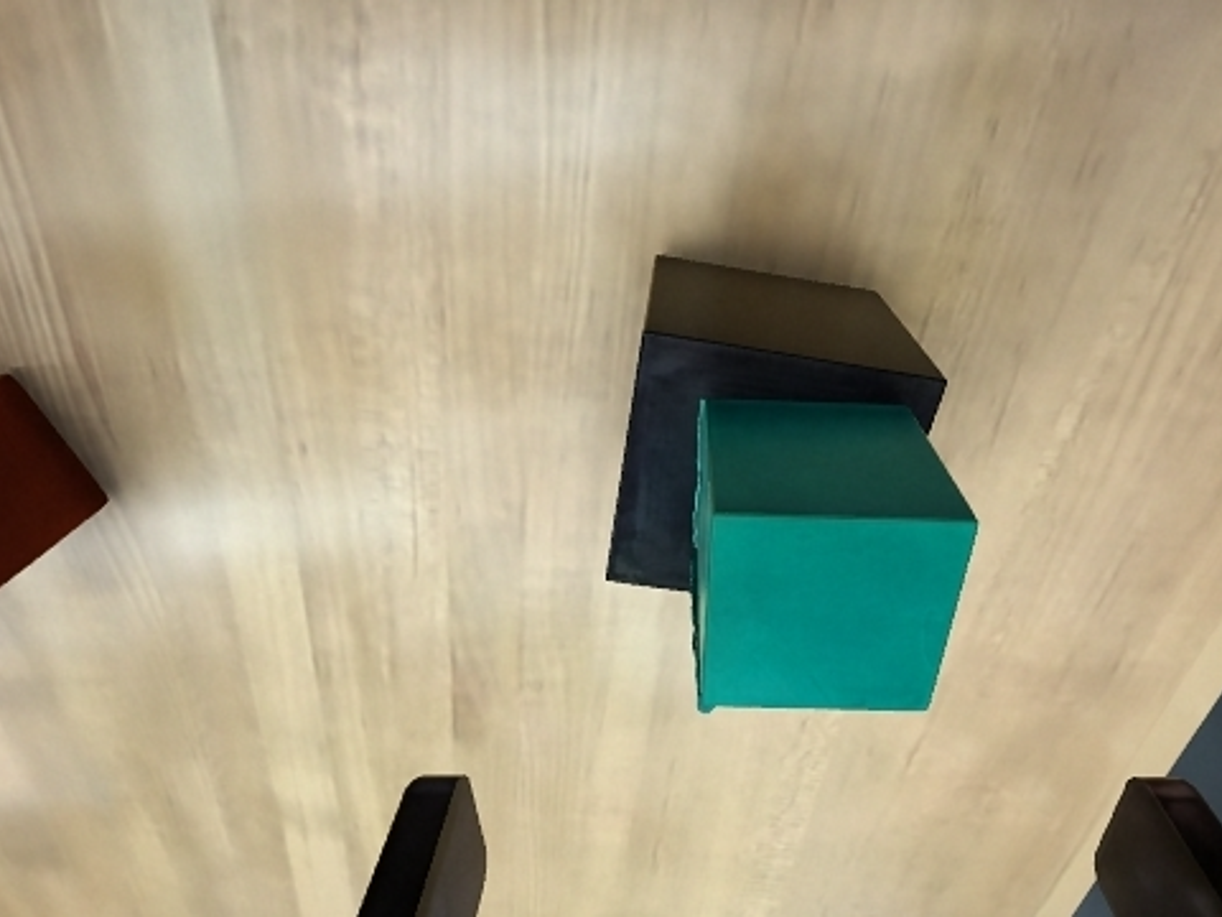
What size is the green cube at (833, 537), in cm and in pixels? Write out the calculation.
Physical span ≈ 6.1 cm
Edge pixels: (828, 710), (837, 402)
Apparent span = √((837 - 828)² + (710 - 402)²) = 308 px
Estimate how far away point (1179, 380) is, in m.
0.229
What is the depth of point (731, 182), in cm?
20.1
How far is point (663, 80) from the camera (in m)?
0.189
